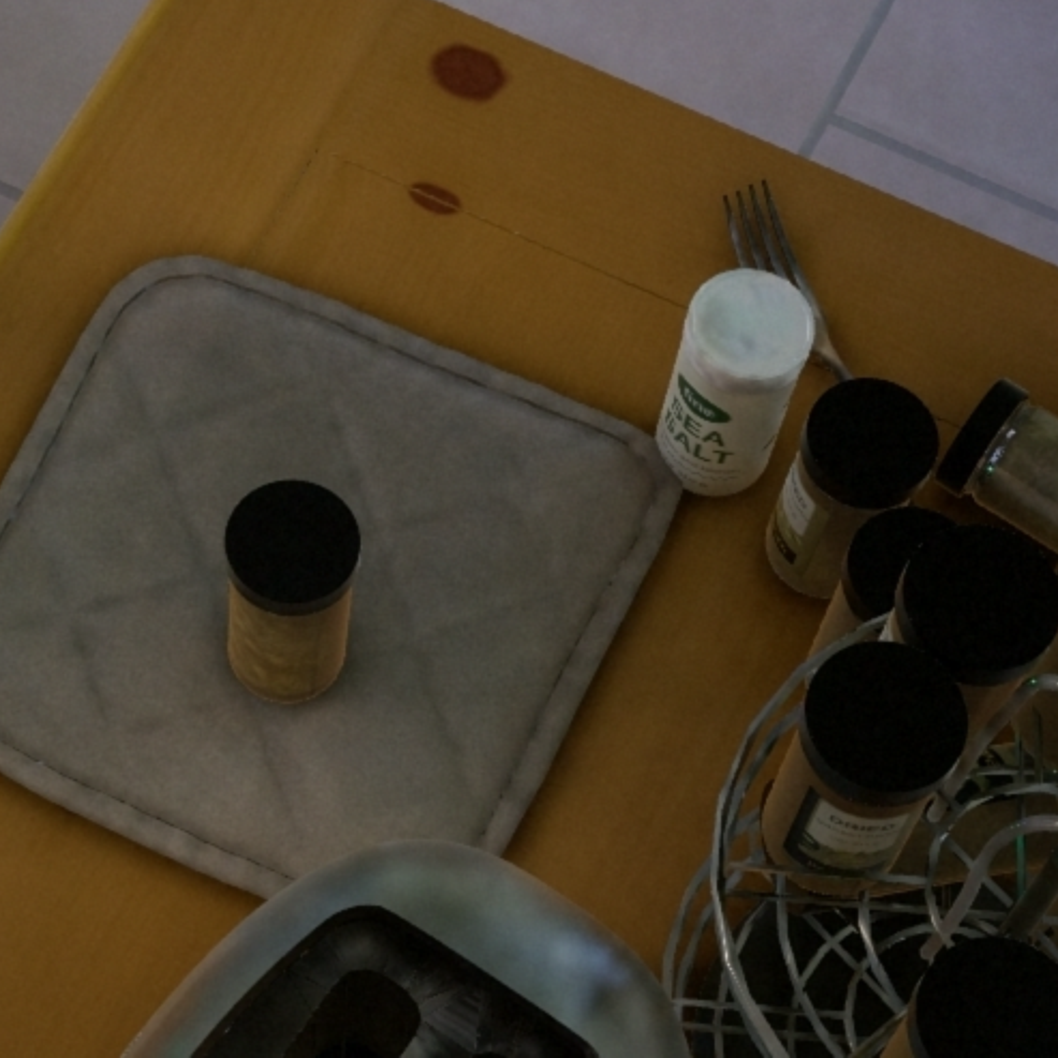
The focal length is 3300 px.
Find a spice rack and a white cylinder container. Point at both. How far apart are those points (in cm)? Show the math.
Spice rack: at (797, 979), depth ≈ 91.8 cm
White cylinder container: at (735, 432), depth ≈ 110.7 cm
Difference in the image plane ≈ 15.3 cm
Depth difference = 110.7 - 91.8 = 18.9 cm
Distance = √(difference in the image plane² + depth difference²) = √(15.3² + 18.9²) = 24.3 cm
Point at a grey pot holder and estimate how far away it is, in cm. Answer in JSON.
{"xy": [490, 649], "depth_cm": 111.5}
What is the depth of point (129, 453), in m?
1.145
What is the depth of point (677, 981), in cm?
104.9
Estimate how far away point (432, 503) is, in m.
1.140
